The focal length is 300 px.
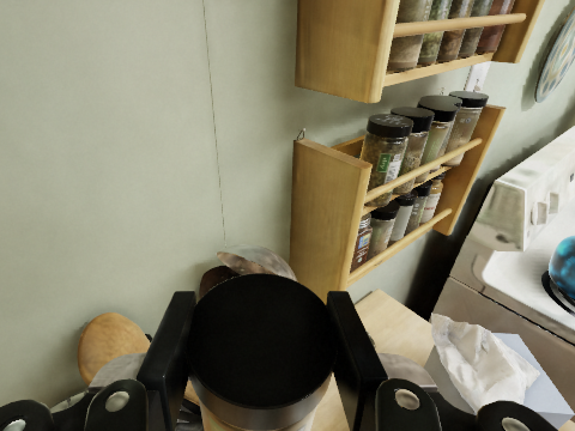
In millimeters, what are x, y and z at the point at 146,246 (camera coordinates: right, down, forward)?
(-138, 30, 280)

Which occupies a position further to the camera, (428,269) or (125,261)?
(428,269)

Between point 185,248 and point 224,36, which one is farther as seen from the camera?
point 185,248

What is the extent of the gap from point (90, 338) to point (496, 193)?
75.8cm

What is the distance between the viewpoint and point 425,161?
1.420 feet

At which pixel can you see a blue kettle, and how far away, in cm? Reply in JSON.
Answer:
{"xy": [573, 268], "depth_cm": 70.1}

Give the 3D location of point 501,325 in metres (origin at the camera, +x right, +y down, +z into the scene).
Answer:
(0.501, 0.260, 0.770)

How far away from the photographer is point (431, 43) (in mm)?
331

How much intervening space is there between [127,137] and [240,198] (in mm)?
137

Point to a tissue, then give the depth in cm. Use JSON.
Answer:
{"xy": [491, 362], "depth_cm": 42.4}

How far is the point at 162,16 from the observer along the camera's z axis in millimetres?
209

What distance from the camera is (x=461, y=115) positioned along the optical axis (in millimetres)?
460

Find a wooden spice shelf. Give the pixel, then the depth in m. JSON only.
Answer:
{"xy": [319, 235], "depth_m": 0.376}

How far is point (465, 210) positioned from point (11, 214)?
105.0 cm

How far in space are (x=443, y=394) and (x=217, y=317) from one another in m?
0.514

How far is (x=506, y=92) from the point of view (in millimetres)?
741

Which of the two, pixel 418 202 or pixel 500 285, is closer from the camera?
pixel 418 202

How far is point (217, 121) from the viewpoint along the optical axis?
0.274 meters

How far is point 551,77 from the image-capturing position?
2.736 feet

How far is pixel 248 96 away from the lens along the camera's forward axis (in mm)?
285
